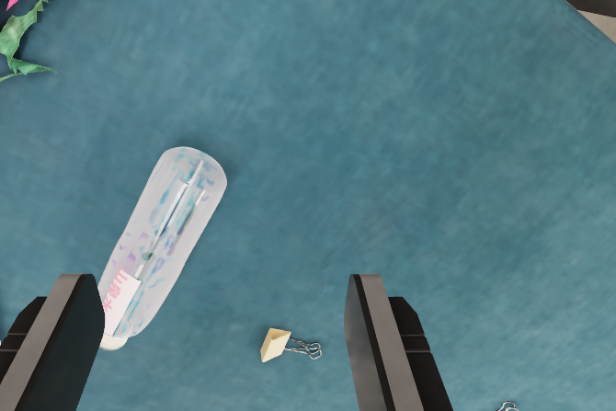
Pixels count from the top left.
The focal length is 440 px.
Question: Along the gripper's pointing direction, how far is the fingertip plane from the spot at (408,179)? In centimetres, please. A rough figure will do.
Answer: The forward distance from the fingertips along the gripper's axis to the spot at (408,179) is 22 centimeters.

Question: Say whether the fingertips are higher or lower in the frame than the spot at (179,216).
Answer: The fingertips are lower in the frame.

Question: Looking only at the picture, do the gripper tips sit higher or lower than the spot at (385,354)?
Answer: The gripper tips are higher in the picture.

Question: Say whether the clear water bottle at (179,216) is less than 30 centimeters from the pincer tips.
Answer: yes

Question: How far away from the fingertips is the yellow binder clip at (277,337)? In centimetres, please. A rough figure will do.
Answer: The yellow binder clip at (277,337) sits 34 centimeters from the gripper's fingertips.

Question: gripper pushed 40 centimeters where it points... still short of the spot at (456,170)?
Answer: no

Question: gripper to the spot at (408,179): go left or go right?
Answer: Relative to the end effector, the spot at (408,179) falls on the right.

